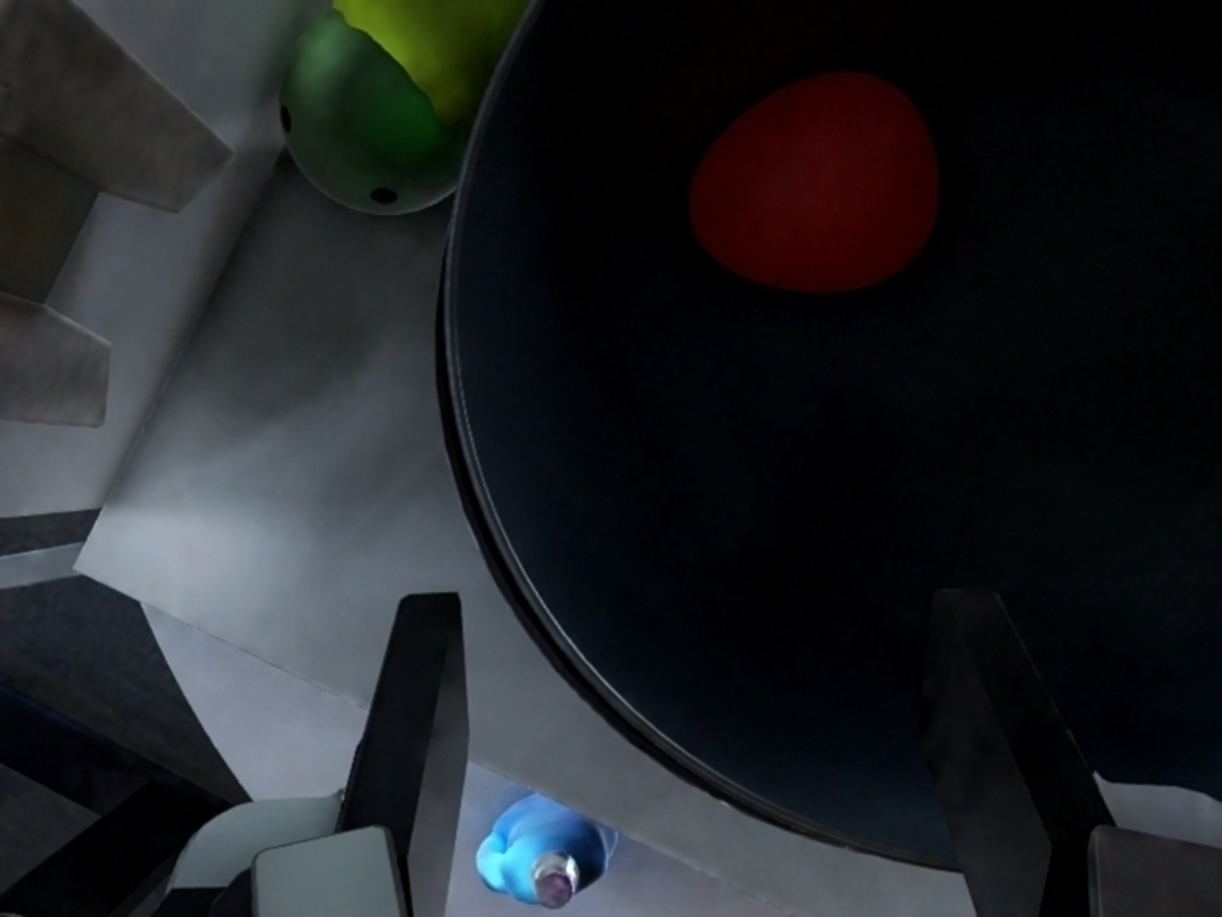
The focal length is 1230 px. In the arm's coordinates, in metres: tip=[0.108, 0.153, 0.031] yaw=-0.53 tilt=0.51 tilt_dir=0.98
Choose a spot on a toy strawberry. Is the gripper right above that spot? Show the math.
Toy strawberry: pixel (867, 185)
Where the gripper would land: (646, 576)
Gap right in the image ~ 0.037 m
Gap up in the image ~ 0.067 m
Image right, in the arm's axes = (cos(yaw), sin(yaw)) = (cos(-0.53), sin(-0.53)) = (0.863, -0.506)
Image up, in the arm's axes = (-sin(yaw), cos(yaw)) = (0.506, 0.863)
Move = gap right * image right + gap up * image up = 0.037 * (0.863, -0.506) + 0.067 * (0.506, 0.863) = (0.066, 0.039) m
Goal = tip + move = (0.108, 0.153) + (0.066, 0.039) = (0.174, 0.192) m
Length of the move = sqrt(0.066**2 + 0.039**2) = 0.077 m
Lined up (within 0.02 m)? 0.077 >= 0.02, so no
